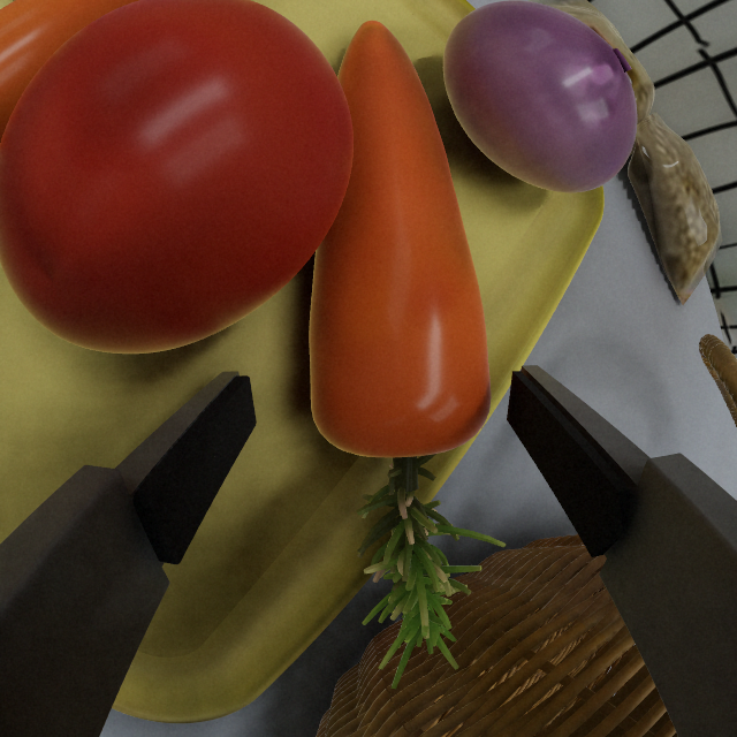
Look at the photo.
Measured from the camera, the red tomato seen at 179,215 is 0.038 metres away.
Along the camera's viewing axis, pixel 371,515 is 0.108 metres out.
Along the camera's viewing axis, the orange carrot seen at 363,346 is 0.074 metres out.
